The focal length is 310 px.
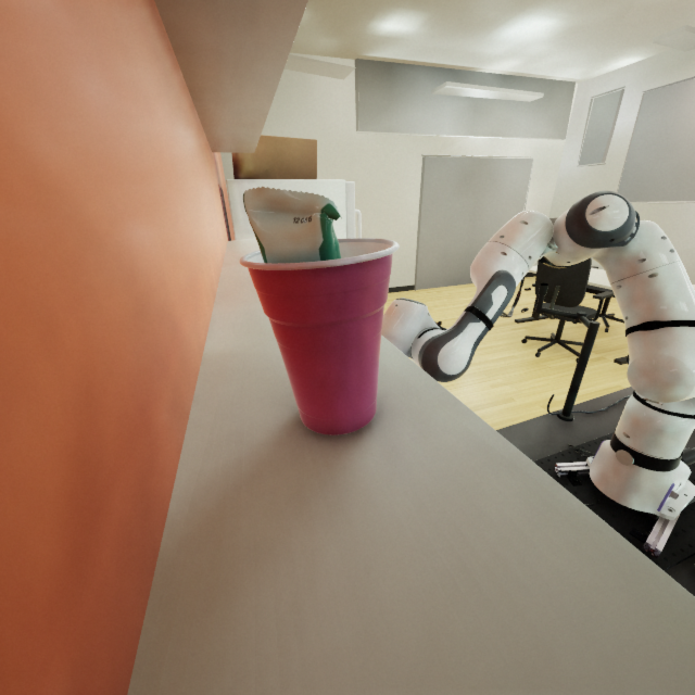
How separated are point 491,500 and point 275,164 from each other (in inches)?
76.10

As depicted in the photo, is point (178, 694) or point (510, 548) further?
point (510, 548)

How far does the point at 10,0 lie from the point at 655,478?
103.4 centimetres

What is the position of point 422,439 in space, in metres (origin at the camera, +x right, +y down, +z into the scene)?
(0.049, 0.060, 0.203)

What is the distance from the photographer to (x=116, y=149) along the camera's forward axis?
7.10 inches

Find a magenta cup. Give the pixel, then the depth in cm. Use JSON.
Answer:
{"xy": [319, 307], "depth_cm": 16.2}

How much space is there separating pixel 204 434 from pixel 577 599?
0.221 m

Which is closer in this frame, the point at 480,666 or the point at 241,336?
the point at 480,666

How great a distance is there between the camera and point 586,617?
114 millimetres

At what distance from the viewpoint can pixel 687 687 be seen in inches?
3.79

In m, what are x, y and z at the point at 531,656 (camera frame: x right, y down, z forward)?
(0.062, 0.104, 0.106)

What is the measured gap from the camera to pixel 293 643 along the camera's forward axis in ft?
0.374

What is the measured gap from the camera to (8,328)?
0.260ft

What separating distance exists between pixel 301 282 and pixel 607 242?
687 millimetres

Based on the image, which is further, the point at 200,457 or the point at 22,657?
the point at 200,457

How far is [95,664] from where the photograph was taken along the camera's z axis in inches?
3.61

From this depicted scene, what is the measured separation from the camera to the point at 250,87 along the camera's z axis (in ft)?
2.388

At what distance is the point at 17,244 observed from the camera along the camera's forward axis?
0.287 ft
